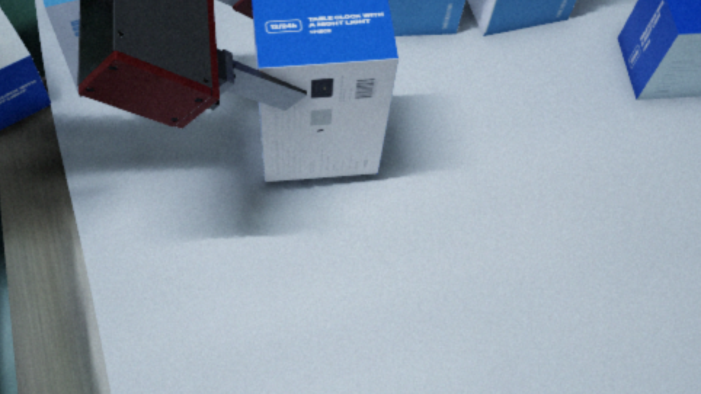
What is the true 3D distance from the point at [655, 330] to the point at [690, 205], in millimeters?
124
depth from camera for the point at [690, 205]
Report lengths in millimeters.
745
Is the point at [202, 198] more than 1000 mm from where the picture was taken? (Y/N)
N
